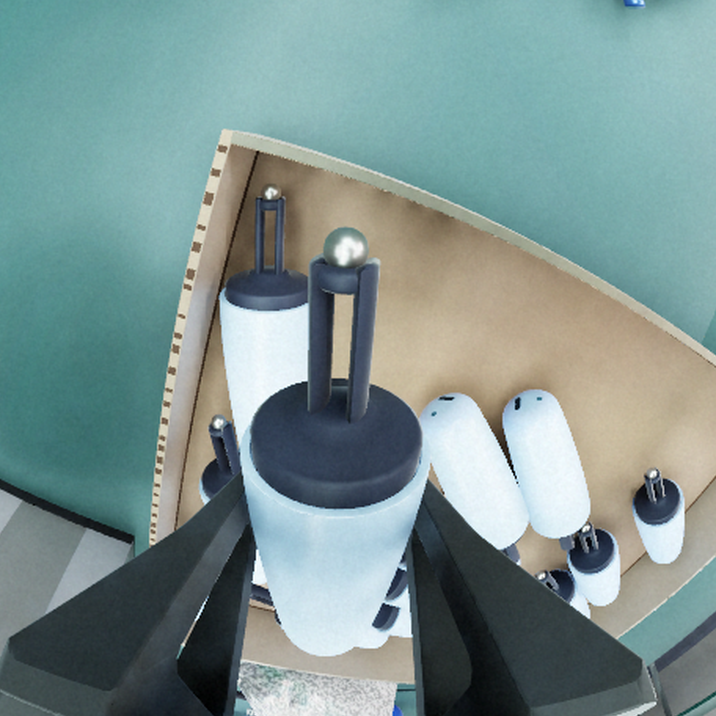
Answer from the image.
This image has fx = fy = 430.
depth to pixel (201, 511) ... 78 millimeters.
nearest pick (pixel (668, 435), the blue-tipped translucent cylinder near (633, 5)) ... The blue-tipped translucent cylinder near (633, 5).
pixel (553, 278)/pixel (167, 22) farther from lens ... Pixel (553, 278).
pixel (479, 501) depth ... 202 millimeters.
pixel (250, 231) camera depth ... 177 millimeters.
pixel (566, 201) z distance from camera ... 176 millimeters.
